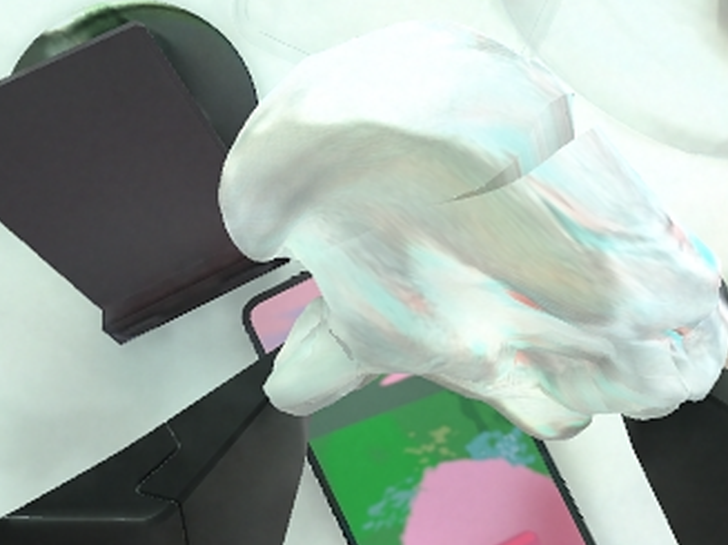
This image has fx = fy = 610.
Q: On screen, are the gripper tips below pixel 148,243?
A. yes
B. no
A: A.
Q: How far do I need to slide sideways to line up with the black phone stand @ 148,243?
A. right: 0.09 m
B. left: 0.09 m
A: B.
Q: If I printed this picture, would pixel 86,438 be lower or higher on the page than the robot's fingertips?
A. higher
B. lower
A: B.
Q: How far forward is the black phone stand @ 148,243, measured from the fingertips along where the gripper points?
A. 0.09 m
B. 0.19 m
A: A.
